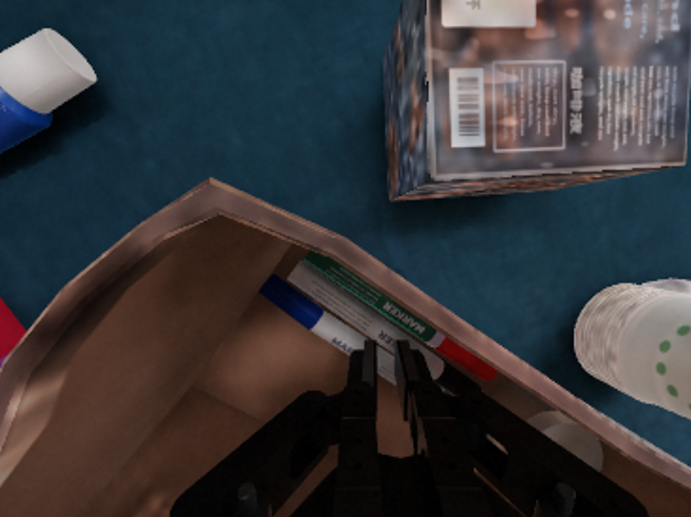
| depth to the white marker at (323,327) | 18.6 centimeters |
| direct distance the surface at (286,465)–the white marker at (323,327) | 8.6 centimeters |
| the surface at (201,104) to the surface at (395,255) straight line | 14.4 centimeters |
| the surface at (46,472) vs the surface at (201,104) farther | The surface at (201,104) |
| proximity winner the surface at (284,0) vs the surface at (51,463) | The surface at (51,463) |
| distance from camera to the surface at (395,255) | 20.3 centimeters |
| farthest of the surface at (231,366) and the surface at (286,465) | The surface at (231,366) |
